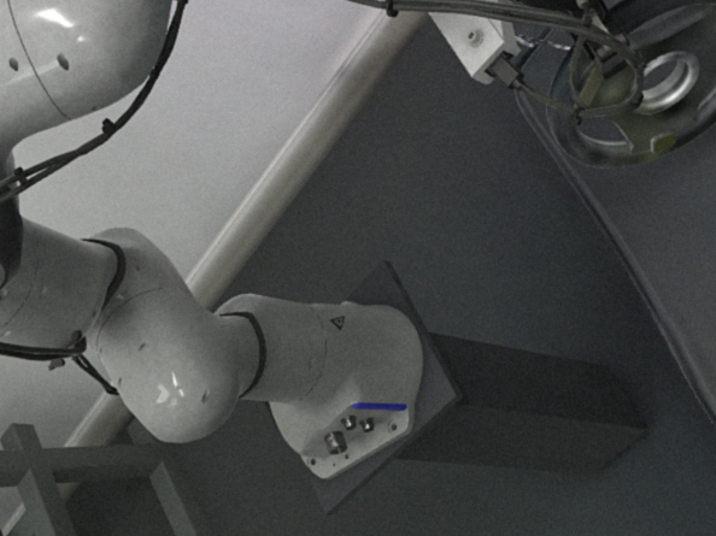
Q: What depth would a depth sensor at the camera report for the weight plate near <681, 107> (feet)?
A: 3.8
Q: How far are pixel <335, 394> and the weight plate near <681, 107> from each other (feet)?
A: 1.6
Q: distance camera pixel <335, 394>
Use feet.
A: 4.5
Q: Depth-wise, which is further back, pixel <236, 327> or pixel <391, 323>?
A: pixel <391, 323>
Q: camera to pixel <485, 345> distance pls
Use feet.
A: 5.5
Q: What's the z-distance of pixel <175, 434> from the camera (feet)?
A: 3.8
